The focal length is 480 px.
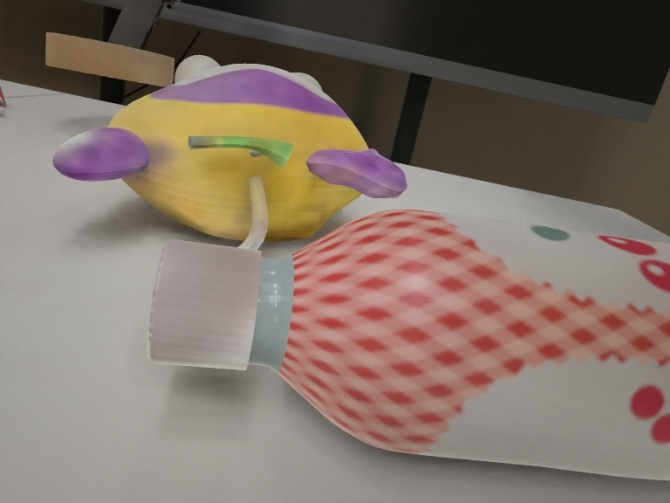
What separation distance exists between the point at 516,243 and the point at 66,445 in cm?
11.6

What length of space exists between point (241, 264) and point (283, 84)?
0.488 ft

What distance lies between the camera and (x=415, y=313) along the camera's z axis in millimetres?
101

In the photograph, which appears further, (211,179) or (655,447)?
(211,179)

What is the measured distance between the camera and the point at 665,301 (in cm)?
11.5

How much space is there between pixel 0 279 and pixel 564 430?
184 millimetres

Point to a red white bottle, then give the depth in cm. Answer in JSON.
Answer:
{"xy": [578, 307], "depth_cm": 10.9}

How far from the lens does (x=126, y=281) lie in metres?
0.19

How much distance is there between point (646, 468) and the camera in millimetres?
118

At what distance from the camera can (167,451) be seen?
0.12 meters

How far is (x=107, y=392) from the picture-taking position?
0.13 m

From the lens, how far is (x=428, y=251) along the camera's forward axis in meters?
0.11

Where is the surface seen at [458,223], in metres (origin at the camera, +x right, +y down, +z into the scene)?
(0.031, -0.007, 0.120)

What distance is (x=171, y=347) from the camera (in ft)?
0.35

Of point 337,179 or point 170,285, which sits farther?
point 337,179

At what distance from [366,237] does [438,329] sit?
2.8cm

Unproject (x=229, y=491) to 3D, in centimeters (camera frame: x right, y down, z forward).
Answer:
(-2.4, 5.4, 10.8)

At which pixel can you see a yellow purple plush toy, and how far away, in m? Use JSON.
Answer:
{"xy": [271, 168], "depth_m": 0.221}

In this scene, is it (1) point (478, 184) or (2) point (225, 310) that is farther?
(1) point (478, 184)
